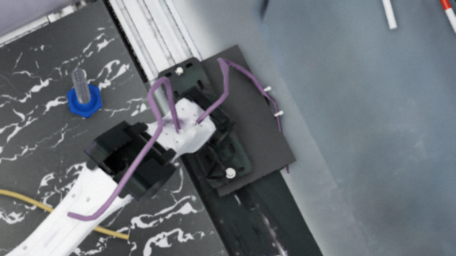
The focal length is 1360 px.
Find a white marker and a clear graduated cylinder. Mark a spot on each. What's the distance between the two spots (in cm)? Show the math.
White marker: pixel (388, 7), depth ≈ 212.6 cm
Clear graduated cylinder: pixel (86, 101), depth ≈ 206.1 cm
Gap across the image ≈ 48.9 cm
Depth gap = 212.6 - 206.1 = 6.5 cm
Total distance = √(gap across the image² + depth gap²) = √(48.9² + 6.5²) = 49.3 cm
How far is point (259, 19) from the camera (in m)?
2.127
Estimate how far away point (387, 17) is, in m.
2.128
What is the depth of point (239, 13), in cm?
212.8
